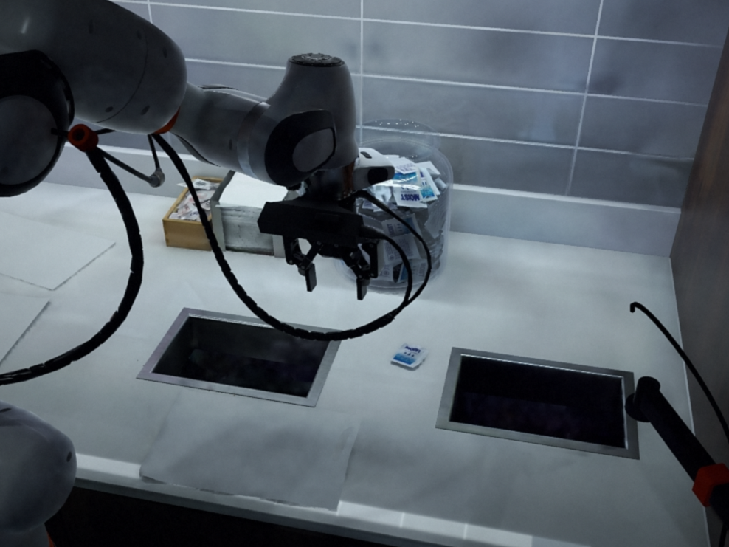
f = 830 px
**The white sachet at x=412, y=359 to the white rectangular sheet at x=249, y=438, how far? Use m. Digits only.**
0.29

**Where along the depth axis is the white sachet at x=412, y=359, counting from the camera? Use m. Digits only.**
1.32

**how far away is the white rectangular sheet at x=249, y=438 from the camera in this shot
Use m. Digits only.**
1.18

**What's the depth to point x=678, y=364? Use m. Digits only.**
1.32

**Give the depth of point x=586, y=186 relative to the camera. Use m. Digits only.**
1.55

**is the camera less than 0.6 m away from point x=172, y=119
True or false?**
false

